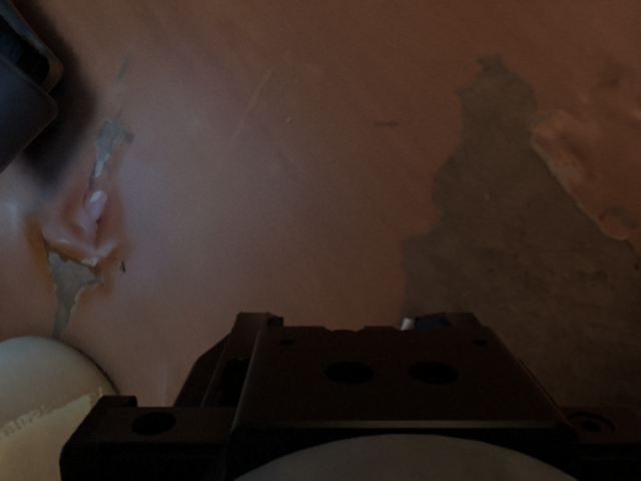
Alignment to the surface at (20,343), two components please: lateral and vertical. A rough figure will do.

15 centimeters to the left, 4 centimeters down

From the fingertips, how far forward (along the gripper axis) is the surface at (20,343)? A rough figure will do.

8 centimeters

Shift needed to aim at the surface at (29,407), excluding any forward motion? A rough figure will do.

12 centimeters to the left, 5 centimeters down

Move the jaws to point at the surface at (4,475): how far each way? A rough figure will do.

12 centimeters to the left, 6 centimeters down

How far must I push the gripper forward so the fingertips line up with the surface at (29,407)? A rough figure will do.

4 centimeters

